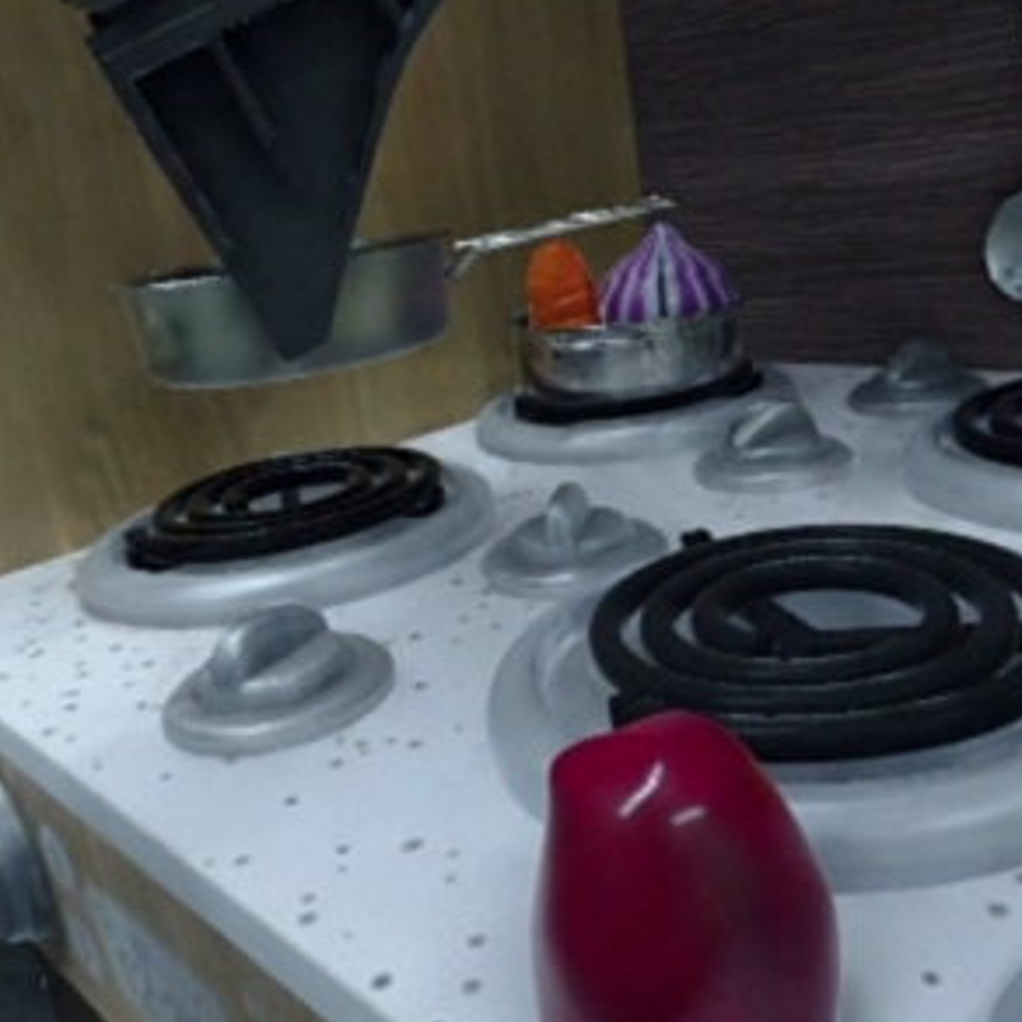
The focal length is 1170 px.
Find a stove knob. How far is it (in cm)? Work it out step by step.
Pixel: (288, 649)
Edges: (196, 681), (339, 633)
Size in the image = √((339 − 196)² + (681 − 633)²) = 151 px
True size ≈ 3.3 cm
Distance = focal length × true size / size in the image = 1170 × 3.3 / 151 = 25.6 cm
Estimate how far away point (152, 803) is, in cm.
23.1
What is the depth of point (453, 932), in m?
0.180
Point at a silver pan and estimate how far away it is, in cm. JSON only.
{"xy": [208, 320], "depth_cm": 29.5}
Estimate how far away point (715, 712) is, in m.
0.202
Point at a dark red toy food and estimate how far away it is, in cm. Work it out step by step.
Pixel: (701, 939)
Edges: (525, 930), (832, 892)
Size in the image = √((832 − 525)² + (930 − 892)²) = 309 px
True size ≈ 3.9 cm
Distance = focal length × true size / size in the image = 1170 × 3.9 / 309 = 14.8 cm
